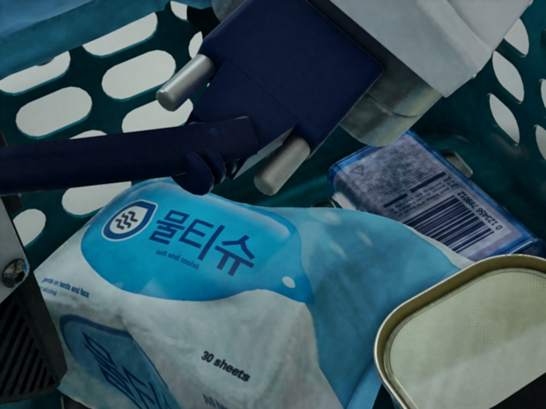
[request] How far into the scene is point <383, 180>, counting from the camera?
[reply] The depth is 301 millimeters.
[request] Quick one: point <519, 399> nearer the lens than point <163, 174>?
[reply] no
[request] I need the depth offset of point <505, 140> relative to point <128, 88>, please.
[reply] Estimated -136 millimeters.
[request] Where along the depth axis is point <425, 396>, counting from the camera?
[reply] It's 201 millimeters away.
